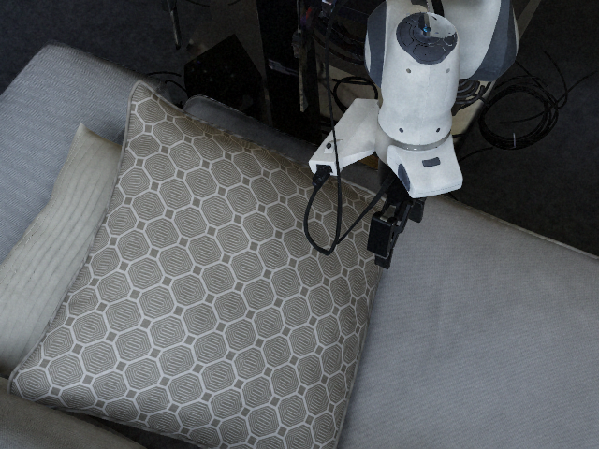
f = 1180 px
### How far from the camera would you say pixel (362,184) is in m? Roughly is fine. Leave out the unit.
2.0

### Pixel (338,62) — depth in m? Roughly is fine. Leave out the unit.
2.4

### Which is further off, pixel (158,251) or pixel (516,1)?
pixel (516,1)

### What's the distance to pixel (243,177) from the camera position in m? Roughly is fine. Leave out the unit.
1.7

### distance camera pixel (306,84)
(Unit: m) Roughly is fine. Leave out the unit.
1.9

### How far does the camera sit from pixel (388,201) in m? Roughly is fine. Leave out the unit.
1.5

